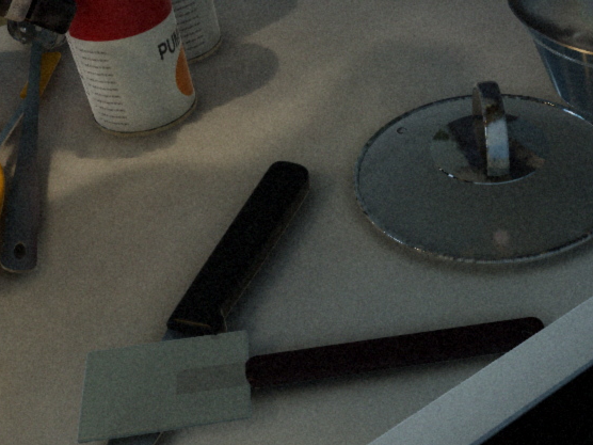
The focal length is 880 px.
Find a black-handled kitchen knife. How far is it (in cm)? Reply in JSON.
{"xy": [285, 179], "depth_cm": 54.9}
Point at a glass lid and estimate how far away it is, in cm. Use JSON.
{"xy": [457, 186], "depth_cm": 52.4}
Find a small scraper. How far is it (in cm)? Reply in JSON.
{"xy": [154, 377], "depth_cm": 44.0}
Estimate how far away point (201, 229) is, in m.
0.54
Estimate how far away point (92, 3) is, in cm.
56.0
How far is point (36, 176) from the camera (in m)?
0.58
